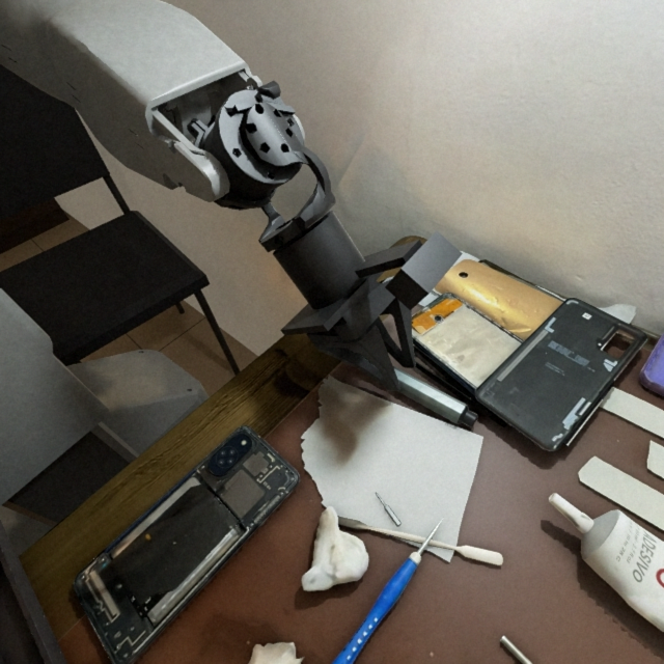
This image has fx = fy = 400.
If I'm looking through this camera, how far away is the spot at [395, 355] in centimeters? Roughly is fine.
approx. 36 cm
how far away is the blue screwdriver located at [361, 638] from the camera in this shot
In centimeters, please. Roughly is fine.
approx. 24 cm
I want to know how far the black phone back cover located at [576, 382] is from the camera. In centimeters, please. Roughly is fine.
approx. 34 cm
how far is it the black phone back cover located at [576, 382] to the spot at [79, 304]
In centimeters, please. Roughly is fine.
approx. 100 cm
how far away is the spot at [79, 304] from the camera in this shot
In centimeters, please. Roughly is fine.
approx. 93 cm
